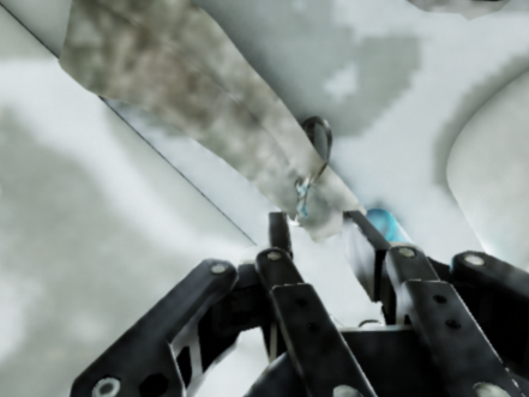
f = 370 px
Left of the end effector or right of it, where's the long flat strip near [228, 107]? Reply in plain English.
Measured against the claw, the long flat strip near [228, 107] lies left.
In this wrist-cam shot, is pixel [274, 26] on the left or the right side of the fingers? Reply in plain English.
Compared with the jaws, pixel [274, 26] is off to the left.
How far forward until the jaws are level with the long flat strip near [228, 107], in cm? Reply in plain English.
The approach-axis offset between the TCP and the long flat strip near [228, 107] is 0.8 centimeters.
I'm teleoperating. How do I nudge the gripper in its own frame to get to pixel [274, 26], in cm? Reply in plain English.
The TCP reaches pixel [274, 26] after a tool-frame translation of 2.0 centimeters left, 8.8 centimeters up and 0.8 centimeters forward.
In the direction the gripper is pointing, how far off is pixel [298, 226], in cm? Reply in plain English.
Along the gripper's pointing direction, pixel [298, 226] lies ahead of the fingertips by 6.2 centimeters.
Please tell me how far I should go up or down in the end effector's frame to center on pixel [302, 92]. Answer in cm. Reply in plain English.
The up/down offset of pixel [302, 92] from the tool axis, in the gripper's own frame, is 6.0 centimeters up.
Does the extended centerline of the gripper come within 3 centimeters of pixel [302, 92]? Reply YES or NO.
NO.
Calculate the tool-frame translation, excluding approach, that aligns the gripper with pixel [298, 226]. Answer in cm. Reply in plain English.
In gripper coordinates, pointing the fingers straight at pixel [298, 226] calls for a shift of 0.3 centimeters right and 2.7 centimeters down.
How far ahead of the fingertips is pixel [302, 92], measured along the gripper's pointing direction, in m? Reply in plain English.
The approach-axis offset between the TCP and pixel [302, 92] is 0.022 meters.
